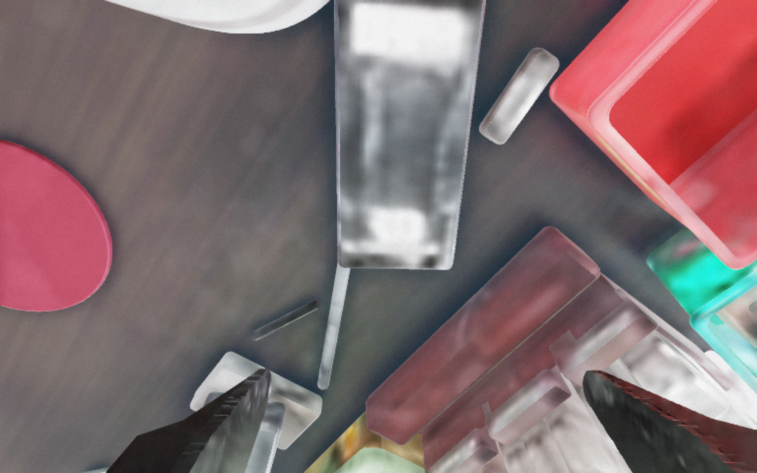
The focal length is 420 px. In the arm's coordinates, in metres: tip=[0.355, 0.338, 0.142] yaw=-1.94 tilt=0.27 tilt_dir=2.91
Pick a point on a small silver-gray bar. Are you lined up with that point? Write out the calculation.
Small silver-gray bar: pixel (542, 72)
Spot straight below the gripper: (398, 225)
Gap right in the image ≈ 0.058 m
Gap up in the image ≈ 0.061 m
Image right, in the arm's axes = (cos(yaw), sin(yaw)) = (cos(-1.94), sin(-1.94)) = (-0.361, -0.933)
Image up, in the arm's axes = (-sin(yaw), cos(yaw)) = (0.933, -0.361)
Move = gap right × image right + gap up × image up = 0.058 × (-0.361, -0.933) + 0.061 × (0.933, -0.361) = (0.036, -0.076) m
Goal = tip + move = (0.355, 0.338) + (0.036, -0.076) = (0.391, 0.262) m
Distance to move = √(0.036² + (-0.076)²) = 0.084 m
Lined up (within 0.02 m)? 0.084 ≥ 0.02, so no
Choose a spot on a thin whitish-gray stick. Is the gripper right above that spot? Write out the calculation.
Thin whitish-gray stick: pixel (338, 305)
Spot straight below the gripper: (398, 225)
Gap right in the image ≈ -0.028 m
Gap up in the image ≈ -0.052 m
Image right, in the arm's axes = (cos(yaw), sin(yaw)) = (cos(-1.94), sin(-1.94)) = (-0.361, -0.933)
Image up, in the arm's axes = (-sin(yaw), cos(yaw)) = (0.933, -0.361)
Move = gap right × image right + gap up × image up = -0.028 × (-0.361, -0.933) + (-0.052) × (0.933, -0.361) = (-0.038, 0.045) m
Goal = tip + move = (0.355, 0.338) + (-0.038, 0.045) = (0.317, 0.383) m
Distance to move = √((-0.038)² + 0.045²) = 0.059 m
Lined up (within 0.02 m)? 0.059 ≥ 0.02, so no
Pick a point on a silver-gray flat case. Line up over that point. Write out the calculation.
Silver-gray flat case: pixel (419, 91)
Spot straight below the gripper: (398, 225)
Gap right in the image ≈ 0.007 m
Gap up in the image ≈ 0.055 m
Image right, in the arm's axes = (cos(yaw), sin(yaw)) = (cos(-1.94), sin(-1.94)) = (-0.361, -0.933)
Image up, in the arm's axes = (-sin(yaw), cos(yaw)) = (0.933, -0.361)
Move = gap right × image right + gap up × image up = 0.007 × (-0.361, -0.933) + 0.055 × (0.933, -0.361) = (0.049, -0.026) m
Goal = tip + move = (0.355, 0.338) + (0.049, -0.026) = (0.404, 0.312) m
Distance to move = √(0.049² + (-0.026)²) = 0.055 m
Lined up already (within 0.02 m)? 0.055 ≥ 0.02, so no
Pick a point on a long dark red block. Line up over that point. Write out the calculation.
Long dark red block: pixel (488, 312)
Spot straight below the gripper: (398, 225)
Gap right in the image ≈ 0.045 m
Gap up in the image ≈ -0.046 m
Image right, in the arm's axes = (cos(yaw), sin(yaw)) = (cos(-1.94), sin(-1.94)) = (-0.361, -0.933)
Image up, in the arm's axes = (-sin(yaw), cos(yaw)) = (0.933, -0.361)
Move = gap right × image right + gap up × image up = 0.045 × (-0.361, -0.933) + (-0.046) × (0.933, -0.361) = (-0.059, -0.025) m
Goal = tip + move = (0.355, 0.338) + (-0.059, -0.025) = (0.296, 0.313) m
Distance to move = √((-0.059)² + (-0.025)²) = 0.064 m
Lined up already (within 0.02 m)? 0.064 ≥ 0.02, so no
